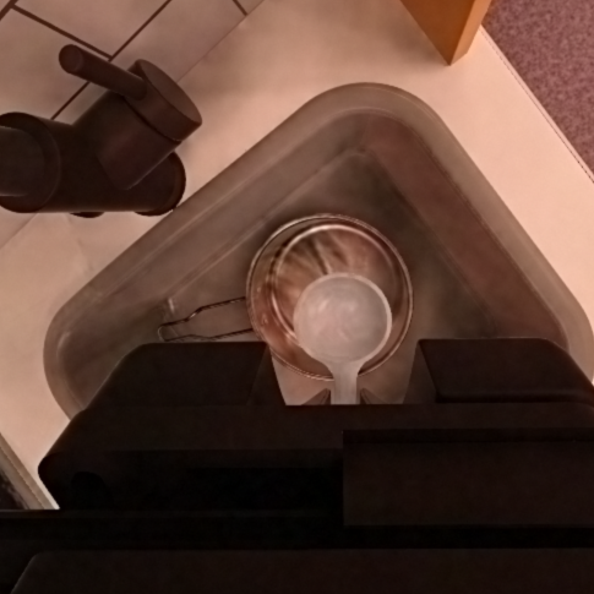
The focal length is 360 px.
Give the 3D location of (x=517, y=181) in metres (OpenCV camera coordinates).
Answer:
(0.096, -0.051, 0.136)

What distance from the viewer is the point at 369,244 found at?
22.2 cm

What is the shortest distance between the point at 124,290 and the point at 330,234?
0.12m

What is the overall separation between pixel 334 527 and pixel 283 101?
0.533 feet

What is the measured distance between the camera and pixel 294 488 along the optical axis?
1.82 inches

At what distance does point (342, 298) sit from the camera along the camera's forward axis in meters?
0.16

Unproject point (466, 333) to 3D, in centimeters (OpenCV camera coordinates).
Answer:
(11.0, 1.7, 22.1)

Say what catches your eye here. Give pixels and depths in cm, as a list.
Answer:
- ladle (344, 337): 16.5 cm
- tap lever (143, 85): 11.7 cm

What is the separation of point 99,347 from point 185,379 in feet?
0.70

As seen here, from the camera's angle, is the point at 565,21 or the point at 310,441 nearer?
the point at 310,441

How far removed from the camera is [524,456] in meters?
0.04

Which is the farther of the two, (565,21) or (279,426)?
(565,21)

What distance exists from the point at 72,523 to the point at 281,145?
0.479 feet

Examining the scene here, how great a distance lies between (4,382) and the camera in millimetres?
242

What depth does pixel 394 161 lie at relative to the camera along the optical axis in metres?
0.18

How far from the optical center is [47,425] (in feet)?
0.79

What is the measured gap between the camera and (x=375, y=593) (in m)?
0.03
